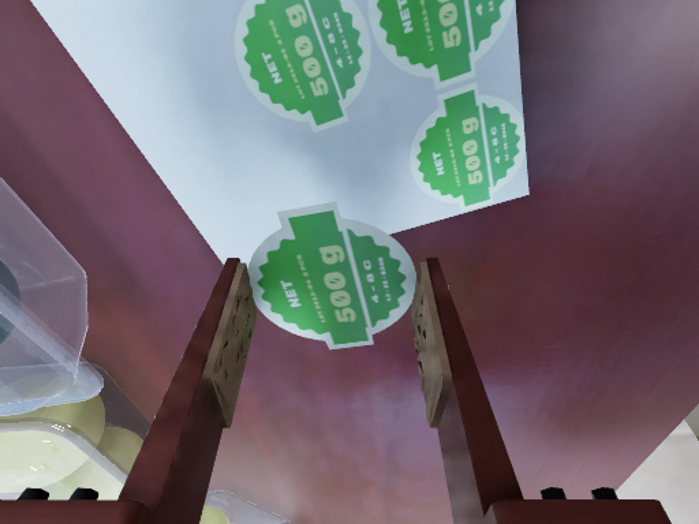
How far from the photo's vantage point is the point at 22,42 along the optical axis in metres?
0.151

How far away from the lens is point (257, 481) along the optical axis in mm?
415

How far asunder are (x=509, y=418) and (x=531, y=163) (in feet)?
0.765

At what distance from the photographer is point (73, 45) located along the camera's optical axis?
0.150 metres

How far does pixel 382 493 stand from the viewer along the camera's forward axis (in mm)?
437

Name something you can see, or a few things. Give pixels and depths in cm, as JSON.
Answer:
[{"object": "green round label", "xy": [288, 270], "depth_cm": 11.8}]

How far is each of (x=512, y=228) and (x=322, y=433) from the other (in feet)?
0.790

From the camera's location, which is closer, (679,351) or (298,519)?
(679,351)

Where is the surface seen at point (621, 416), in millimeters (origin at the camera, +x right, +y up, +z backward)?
(222, -126, -332)

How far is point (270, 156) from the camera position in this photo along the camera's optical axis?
0.179 m

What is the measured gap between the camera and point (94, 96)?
6.45 inches

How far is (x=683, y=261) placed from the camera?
8.74 inches

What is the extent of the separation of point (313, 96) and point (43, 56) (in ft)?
0.336

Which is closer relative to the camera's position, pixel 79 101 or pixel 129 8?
pixel 129 8

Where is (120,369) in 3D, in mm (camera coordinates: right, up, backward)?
(-161, -75, -287)

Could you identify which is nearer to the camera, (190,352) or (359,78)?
(190,352)

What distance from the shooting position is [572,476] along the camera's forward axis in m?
0.410

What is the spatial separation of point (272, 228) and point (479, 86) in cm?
11.3
